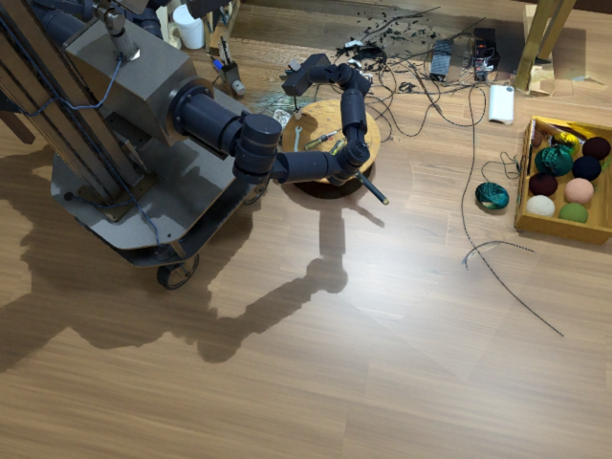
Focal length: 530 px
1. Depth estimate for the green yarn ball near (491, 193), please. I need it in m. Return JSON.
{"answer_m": 1.87}
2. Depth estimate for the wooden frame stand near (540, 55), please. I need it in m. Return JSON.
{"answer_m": 2.15}
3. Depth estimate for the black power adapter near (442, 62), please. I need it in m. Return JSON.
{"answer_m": 2.17}
